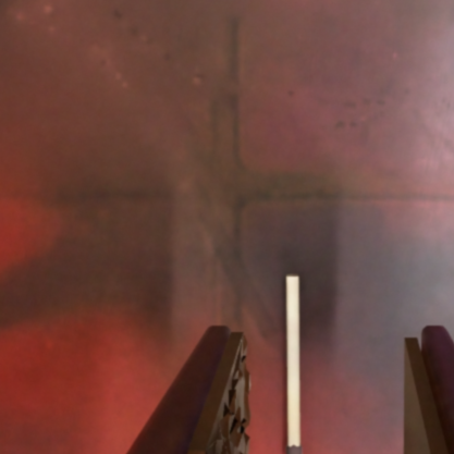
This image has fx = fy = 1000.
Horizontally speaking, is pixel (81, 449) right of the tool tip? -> No.
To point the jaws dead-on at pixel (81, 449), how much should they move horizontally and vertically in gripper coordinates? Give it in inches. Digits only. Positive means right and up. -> -2.0, -1.0
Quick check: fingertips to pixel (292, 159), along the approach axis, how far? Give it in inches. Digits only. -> 1.6
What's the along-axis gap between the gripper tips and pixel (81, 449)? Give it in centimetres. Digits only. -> 4.2
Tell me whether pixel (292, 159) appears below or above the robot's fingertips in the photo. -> Above.
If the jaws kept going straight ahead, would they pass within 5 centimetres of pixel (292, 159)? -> Yes.
